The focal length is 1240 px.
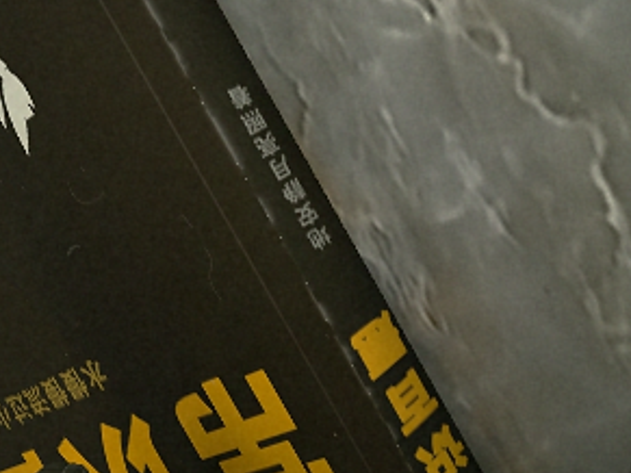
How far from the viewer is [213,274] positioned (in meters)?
0.173

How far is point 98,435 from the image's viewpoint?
0.203m

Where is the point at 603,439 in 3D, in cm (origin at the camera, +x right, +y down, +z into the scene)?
(3.8, 2.6, 16.0)

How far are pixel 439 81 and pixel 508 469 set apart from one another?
56 millimetres

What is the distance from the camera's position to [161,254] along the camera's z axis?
0.177 meters

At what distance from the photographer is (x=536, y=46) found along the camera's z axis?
14.3cm

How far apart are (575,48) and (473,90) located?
0.015m

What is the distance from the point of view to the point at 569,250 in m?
0.151

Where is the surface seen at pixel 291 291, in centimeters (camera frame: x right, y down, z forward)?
(-0.3, 0.7, 16.6)

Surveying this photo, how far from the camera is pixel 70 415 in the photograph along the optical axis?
0.206m

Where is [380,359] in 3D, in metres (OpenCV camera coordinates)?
(0.009, 0.017, 0.168)

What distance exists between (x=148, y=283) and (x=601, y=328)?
6.6 cm

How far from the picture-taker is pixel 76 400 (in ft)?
0.666

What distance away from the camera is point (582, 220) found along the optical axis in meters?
0.148

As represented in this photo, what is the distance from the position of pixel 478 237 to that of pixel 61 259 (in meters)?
0.068

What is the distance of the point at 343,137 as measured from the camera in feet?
0.542

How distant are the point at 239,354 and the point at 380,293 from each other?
0.022m
